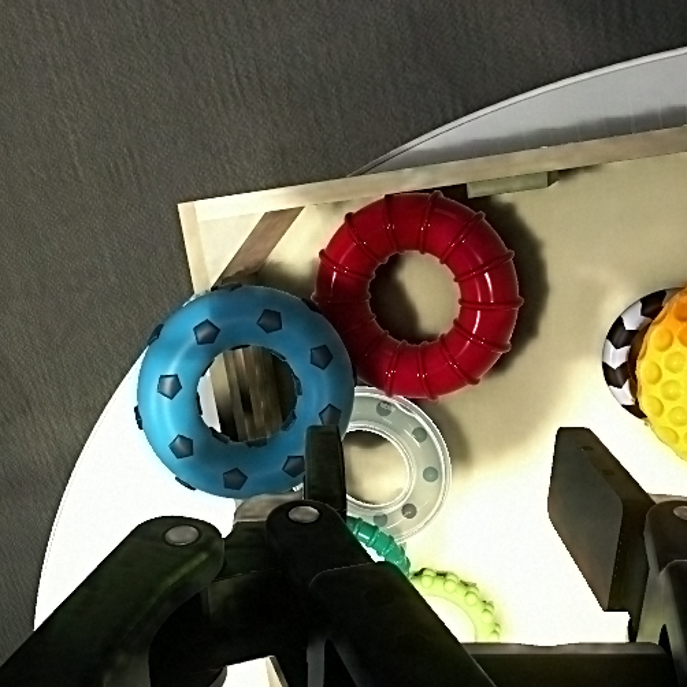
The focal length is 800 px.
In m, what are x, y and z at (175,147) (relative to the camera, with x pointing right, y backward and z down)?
(-0.325, -1.555, -0.378)

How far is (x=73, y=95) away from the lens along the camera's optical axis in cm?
159.8

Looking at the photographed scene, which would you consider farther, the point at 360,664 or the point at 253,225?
the point at 253,225

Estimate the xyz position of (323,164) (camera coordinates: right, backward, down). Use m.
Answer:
(-0.037, -1.472, -0.324)

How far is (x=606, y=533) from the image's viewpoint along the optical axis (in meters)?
0.139

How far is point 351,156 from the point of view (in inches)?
57.20

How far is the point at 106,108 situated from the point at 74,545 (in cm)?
127.7

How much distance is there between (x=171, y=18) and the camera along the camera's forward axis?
1496 mm

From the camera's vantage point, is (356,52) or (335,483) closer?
(335,483)

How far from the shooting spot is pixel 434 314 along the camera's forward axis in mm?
375

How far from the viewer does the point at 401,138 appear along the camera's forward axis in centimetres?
141.8

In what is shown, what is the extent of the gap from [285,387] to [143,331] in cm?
133.3

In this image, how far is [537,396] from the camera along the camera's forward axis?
0.368 metres

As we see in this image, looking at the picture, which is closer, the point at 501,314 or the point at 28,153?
the point at 501,314

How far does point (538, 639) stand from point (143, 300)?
1.389m

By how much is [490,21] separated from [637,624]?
1.339m

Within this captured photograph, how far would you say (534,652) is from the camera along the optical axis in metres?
0.097
